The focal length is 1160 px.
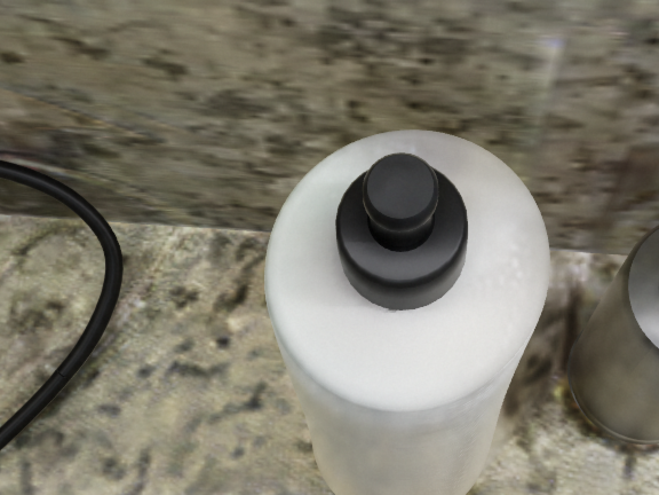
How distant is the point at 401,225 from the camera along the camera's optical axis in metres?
0.221

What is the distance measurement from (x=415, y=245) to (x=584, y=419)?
20.8 cm

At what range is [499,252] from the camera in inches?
10.00

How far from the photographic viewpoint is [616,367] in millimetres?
358

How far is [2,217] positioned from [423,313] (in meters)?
0.261

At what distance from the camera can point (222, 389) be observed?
1.412ft

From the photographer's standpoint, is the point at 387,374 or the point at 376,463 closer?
the point at 387,374

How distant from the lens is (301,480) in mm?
417

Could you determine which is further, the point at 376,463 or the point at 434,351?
the point at 376,463

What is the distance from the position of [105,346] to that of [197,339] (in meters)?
0.035

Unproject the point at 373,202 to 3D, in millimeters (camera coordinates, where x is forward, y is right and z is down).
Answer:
(222, 8, -9)

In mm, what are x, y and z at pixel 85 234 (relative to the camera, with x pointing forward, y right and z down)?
(456, -96, -5)

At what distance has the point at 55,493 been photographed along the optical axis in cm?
42.0

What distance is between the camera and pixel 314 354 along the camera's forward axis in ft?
0.823

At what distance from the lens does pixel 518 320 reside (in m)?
0.251

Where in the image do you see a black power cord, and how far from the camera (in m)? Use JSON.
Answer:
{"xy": [2, 439], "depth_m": 0.421}

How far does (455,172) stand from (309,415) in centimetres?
8.1
